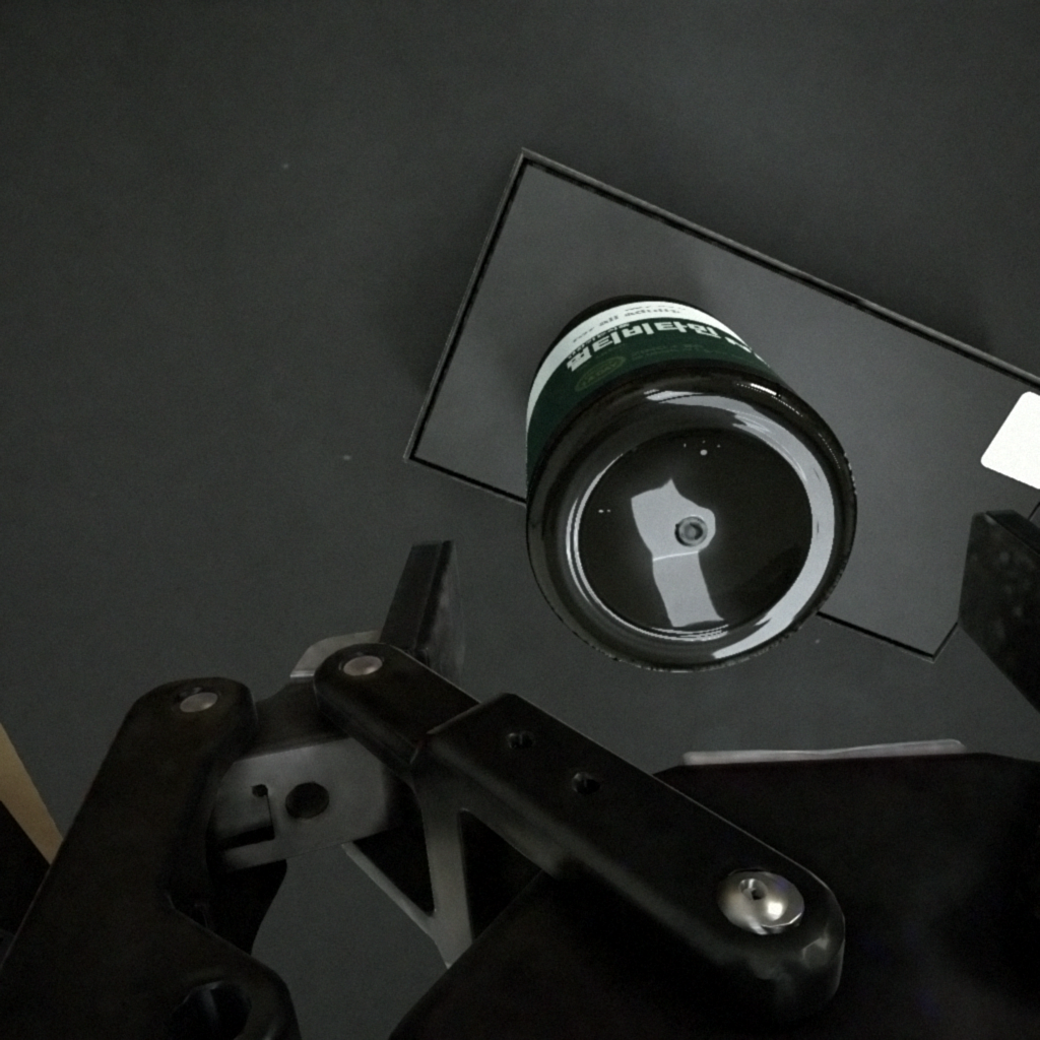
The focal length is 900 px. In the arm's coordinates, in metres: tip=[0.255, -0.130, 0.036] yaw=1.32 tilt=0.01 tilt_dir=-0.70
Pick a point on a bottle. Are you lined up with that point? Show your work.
Bottle: pixel (693, 527)
Going straight down, the gripper lands at: (686, 528)
Gap right in the picture ~ 0.001 m
Gap up in the picture ~ 0.000 m
Picture right, in the arm's axes = (cos(yaw), sin(yaw)) = (cos(1.32), sin(1.32)) = (0.248, 0.969)
Picture up, in the arm's axes = (-sin(yaw), cos(yaw)) = (-0.969, 0.248)
Move = gap right * picture right + gap up * picture up = 0.001 * (0.248, 0.969) + 0.000 * (-0.969, 0.248) = (0.000, 0.001) m
Goal = tip + move = (0.255, -0.130) + (0.000, 0.001) = (0.255, -0.129) m
Length of the move = sqrt(0.000**2 + 0.001**2) = 0.001 m
Lined up (within 0.02 m)? 0.001 < 0.02, so yes
